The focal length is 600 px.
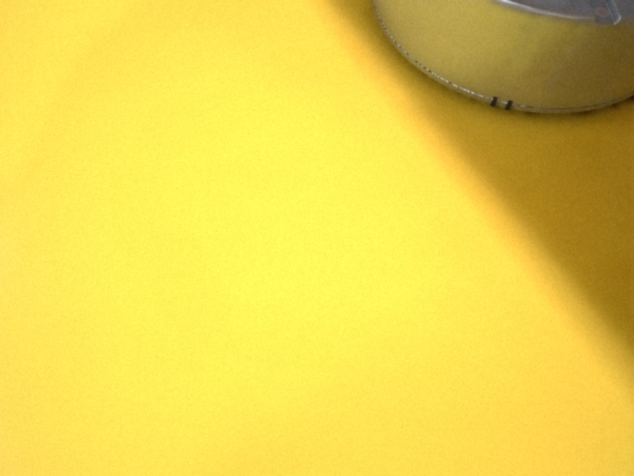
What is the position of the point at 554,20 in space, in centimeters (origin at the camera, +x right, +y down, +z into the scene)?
(5.5, -5.0, 13.8)

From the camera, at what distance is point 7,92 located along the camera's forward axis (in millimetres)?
165

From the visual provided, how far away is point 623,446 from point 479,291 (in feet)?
0.139

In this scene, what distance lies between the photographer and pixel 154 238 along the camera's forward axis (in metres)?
0.143

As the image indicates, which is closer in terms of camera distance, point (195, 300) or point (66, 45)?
point (195, 300)

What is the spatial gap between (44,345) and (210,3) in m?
0.115

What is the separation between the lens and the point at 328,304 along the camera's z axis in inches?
5.34

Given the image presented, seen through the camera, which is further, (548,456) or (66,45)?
(66,45)

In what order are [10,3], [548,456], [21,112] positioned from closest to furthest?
[548,456], [21,112], [10,3]

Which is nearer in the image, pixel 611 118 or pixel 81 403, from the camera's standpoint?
pixel 81 403

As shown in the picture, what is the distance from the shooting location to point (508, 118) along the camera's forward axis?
165 millimetres

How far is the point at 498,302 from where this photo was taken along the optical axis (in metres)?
0.137

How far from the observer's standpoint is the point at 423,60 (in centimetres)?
16.8

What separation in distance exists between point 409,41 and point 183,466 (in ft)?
0.405

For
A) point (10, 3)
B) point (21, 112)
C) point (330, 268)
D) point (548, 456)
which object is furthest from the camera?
point (10, 3)

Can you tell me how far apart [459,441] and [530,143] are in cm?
8.3

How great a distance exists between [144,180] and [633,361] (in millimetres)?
122

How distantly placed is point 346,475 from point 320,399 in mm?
16

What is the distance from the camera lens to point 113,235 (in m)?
0.143

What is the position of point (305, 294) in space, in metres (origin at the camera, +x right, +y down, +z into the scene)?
(-0.003, 0.013, 0.137)

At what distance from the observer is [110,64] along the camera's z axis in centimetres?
17.2

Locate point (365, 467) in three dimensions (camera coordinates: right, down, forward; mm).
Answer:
(10, 45, 118)

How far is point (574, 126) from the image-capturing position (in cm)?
16.4
